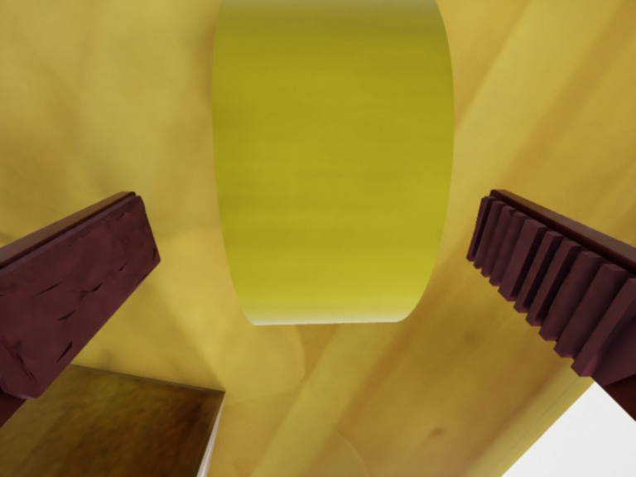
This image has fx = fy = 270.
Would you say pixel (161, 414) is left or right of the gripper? left
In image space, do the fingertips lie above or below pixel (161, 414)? above
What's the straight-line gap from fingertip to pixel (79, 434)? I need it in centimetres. 22.1 cm
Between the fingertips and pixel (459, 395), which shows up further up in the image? the fingertips
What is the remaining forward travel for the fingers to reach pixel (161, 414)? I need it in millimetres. 48 mm
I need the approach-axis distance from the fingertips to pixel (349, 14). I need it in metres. 0.007 m
